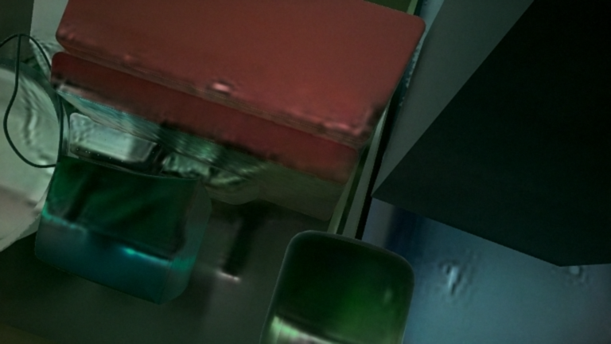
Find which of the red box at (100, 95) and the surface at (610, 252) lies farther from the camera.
The red box at (100, 95) lies farther out.
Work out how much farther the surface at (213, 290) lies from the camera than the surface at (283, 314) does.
17.8 cm farther.
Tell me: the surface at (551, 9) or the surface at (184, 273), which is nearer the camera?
The surface at (551, 9), I think.
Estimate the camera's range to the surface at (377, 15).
That's 29.5 cm.
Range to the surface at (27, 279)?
40.5 cm from the camera.
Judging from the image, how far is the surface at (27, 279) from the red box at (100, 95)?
It comes to 24.2 cm.
